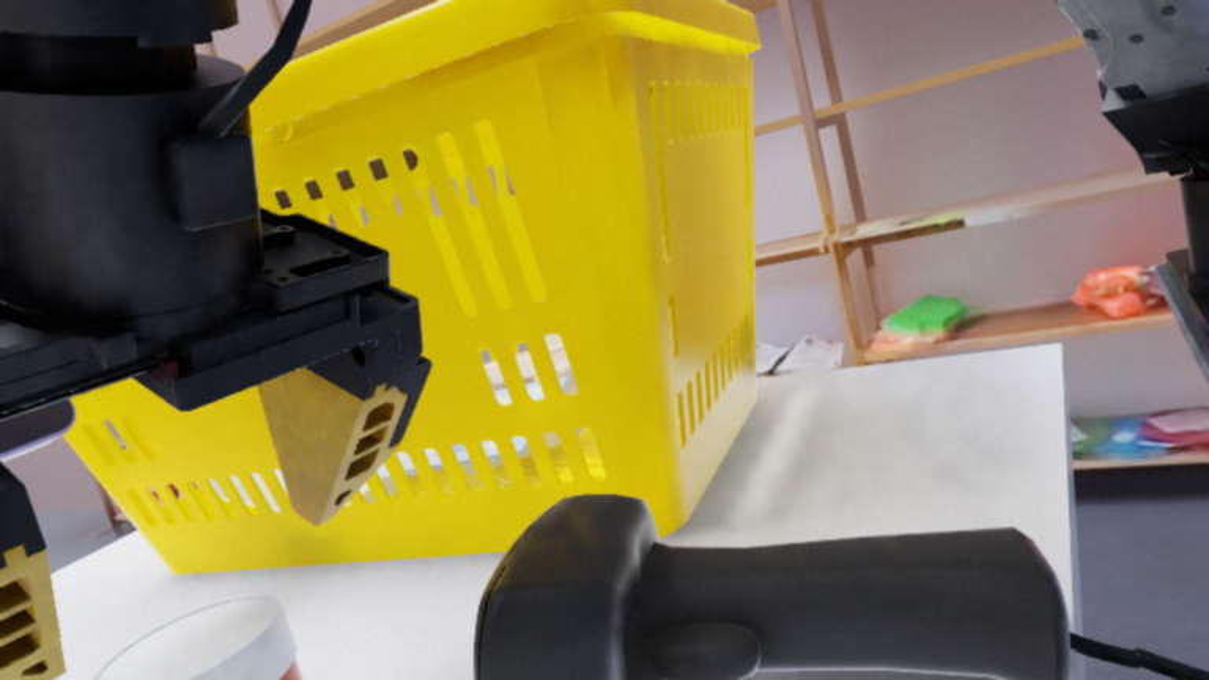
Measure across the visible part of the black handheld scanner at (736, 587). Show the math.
Actual span ≈ 13.9 cm
Edges: (486, 587), (1061, 587)
Apparent span = 1061 - 486 = 575 px
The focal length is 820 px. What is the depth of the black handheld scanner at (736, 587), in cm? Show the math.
Depth = focal length · actual span / apparent span = 820 · 13.9 / 575 = 19.8 cm
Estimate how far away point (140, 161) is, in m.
0.161
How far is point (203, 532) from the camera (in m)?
0.458
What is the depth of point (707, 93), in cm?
39.9
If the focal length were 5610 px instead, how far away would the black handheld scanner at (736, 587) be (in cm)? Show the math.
Depth = focal length · actual span / apparent span = 5610 · 13.9 / 575 = 135.6 cm
